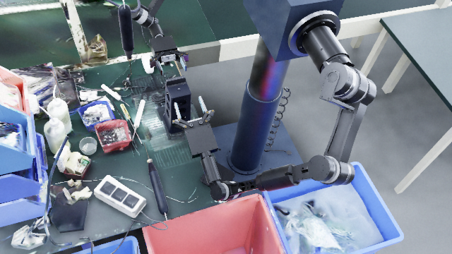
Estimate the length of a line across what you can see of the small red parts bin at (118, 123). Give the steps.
Actual size ≈ 12.1 cm
Edge pixels: (108, 119), (118, 149)
Size in pixels = √((118 − 108)² + (149 − 119)²) = 32 px
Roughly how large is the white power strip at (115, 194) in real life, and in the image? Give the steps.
Actual size ≈ 17.2 cm
Edge pixels: (99, 184), (140, 211)
Size in pixels = √((140 − 99)² + (211 − 184)²) = 49 px
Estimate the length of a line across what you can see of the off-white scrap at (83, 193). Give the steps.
Actual size ≈ 5.8 cm
Edge pixels: (74, 198), (90, 191)
Size in pixels = √((90 − 74)² + (198 − 191)²) = 17 px
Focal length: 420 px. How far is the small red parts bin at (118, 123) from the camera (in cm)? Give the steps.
Depth = focal length × actual size / size in pixels = 420 × 12.1 / 32 = 158.8 cm
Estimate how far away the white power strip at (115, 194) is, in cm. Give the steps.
Depth = focal length × actual size / size in pixels = 420 × 17.2 / 49 = 147.4 cm
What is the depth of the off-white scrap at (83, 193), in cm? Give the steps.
Depth = focal length × actual size / size in pixels = 420 × 5.8 / 17 = 143.3 cm
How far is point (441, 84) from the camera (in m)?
2.001
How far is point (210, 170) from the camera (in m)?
1.400
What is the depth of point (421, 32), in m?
2.215
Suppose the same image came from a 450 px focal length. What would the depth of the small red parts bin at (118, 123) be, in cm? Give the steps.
Depth = focal length × actual size / size in pixels = 450 × 12.1 / 32 = 170.2 cm
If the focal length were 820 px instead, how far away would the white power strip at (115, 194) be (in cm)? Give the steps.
Depth = focal length × actual size / size in pixels = 820 × 17.2 / 49 = 287.8 cm
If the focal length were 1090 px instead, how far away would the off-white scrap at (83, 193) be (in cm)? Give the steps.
Depth = focal length × actual size / size in pixels = 1090 × 5.8 / 17 = 371.9 cm
